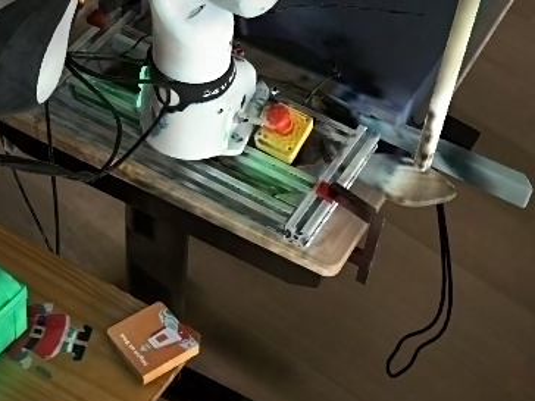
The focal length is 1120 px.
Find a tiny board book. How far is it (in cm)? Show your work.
Pixel: (165, 337)
Opposite edges: (122, 359), (180, 324)
Apparent size = sqrt((180 - 122)^2 + (359 - 324)^2) = 68 px
True size ≈ 7.3 cm
Distance = focal length * true size / apparent size = 1120 * 7.3 / 68 = 120.2 cm
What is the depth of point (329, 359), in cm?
236.3
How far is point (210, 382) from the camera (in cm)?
217.5
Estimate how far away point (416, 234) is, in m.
2.613
